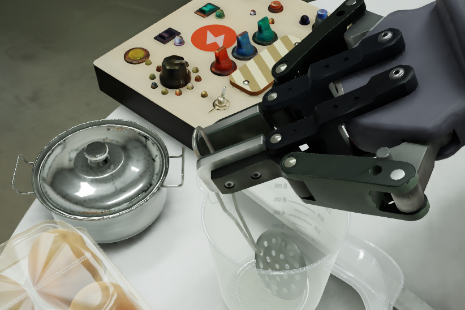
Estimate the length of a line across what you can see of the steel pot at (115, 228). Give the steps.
True size ≈ 10.1 cm
Edges: (47, 143), (162, 207)
Size in the image = √((162 − 47)² + (207 − 143)²) = 132 px
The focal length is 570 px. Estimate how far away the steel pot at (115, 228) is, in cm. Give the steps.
Depth = focal length × true size ÷ size in the image = 570 × 10.1 ÷ 132 = 43.6 cm
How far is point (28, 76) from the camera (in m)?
1.736
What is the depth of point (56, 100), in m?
1.659
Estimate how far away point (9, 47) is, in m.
1.835
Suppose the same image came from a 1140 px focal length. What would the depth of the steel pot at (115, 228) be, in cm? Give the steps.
Depth = focal length × true size ÷ size in the image = 1140 × 10.1 ÷ 132 = 87.2 cm
